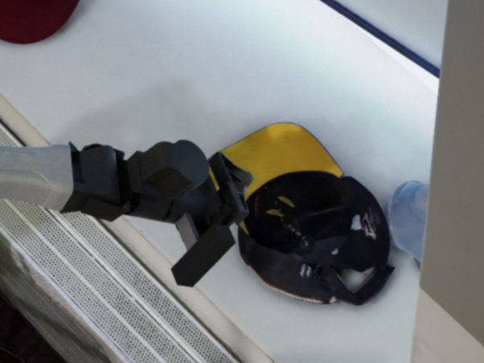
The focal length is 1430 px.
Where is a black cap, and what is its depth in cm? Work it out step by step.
Position in the image: (283, 220)
Endpoints: (289, 122), (327, 304)
Size in pixels = √((327 − 289)² + (304 − 122)²) = 186 px
Real size ≈ 25.9 cm
Depth = focal length × real size / size in pixels = 1430 × 25.9 / 186 = 199.1 cm
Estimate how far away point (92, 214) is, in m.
1.684
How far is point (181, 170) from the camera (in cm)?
166.4
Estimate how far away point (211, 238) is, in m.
1.709
